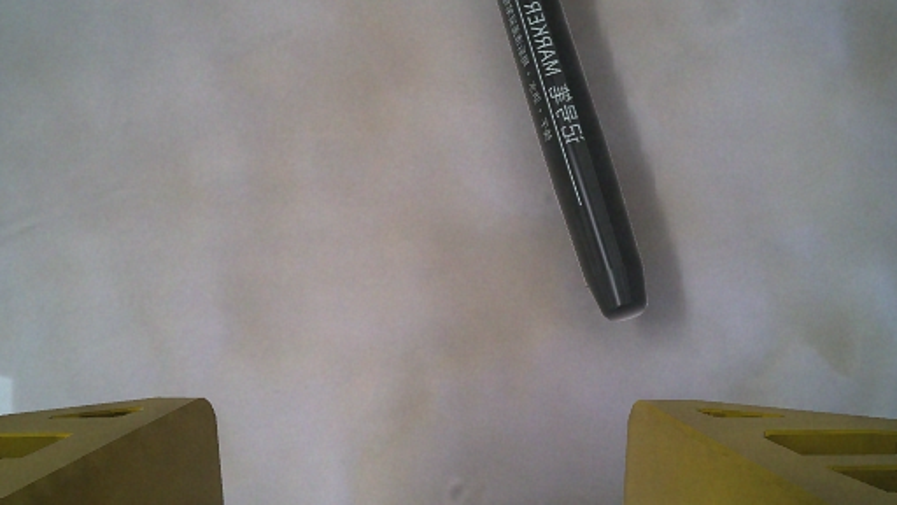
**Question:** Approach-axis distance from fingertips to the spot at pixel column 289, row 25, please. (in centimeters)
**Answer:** 11.7

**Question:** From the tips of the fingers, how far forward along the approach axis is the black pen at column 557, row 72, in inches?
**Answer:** 3.3

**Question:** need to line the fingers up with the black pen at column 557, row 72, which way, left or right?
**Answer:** right

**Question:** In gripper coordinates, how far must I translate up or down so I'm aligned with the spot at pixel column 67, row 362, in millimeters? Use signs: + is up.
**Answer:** -26

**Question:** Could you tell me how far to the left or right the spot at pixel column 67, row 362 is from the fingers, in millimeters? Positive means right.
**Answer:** -61

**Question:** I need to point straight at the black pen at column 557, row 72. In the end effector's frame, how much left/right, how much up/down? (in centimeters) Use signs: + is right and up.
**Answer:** (2.0, 2.1)

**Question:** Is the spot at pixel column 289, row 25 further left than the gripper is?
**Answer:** Yes.

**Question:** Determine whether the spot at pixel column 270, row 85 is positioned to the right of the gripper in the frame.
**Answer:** No.

